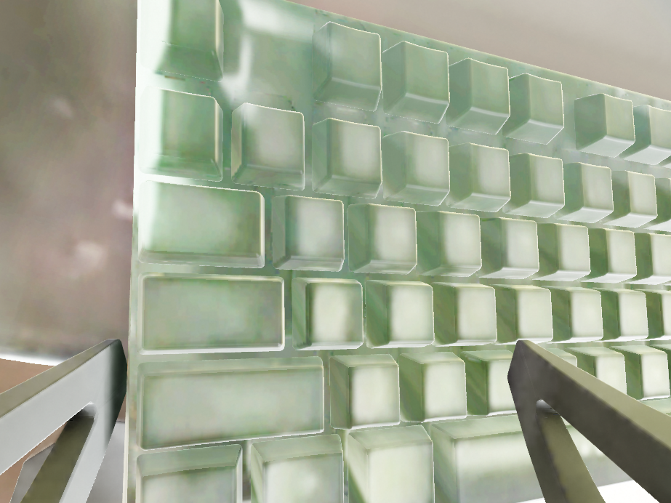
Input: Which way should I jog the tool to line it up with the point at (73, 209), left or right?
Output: left
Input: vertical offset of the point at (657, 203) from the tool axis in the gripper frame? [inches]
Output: 0.9 in up
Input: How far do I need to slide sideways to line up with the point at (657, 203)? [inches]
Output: 4.6 in right
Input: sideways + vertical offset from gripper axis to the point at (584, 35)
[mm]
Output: 113 mm right, 75 mm up
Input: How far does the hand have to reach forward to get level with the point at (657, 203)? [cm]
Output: ~4.6 cm
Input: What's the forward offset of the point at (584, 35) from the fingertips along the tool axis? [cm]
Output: ~10.9 cm
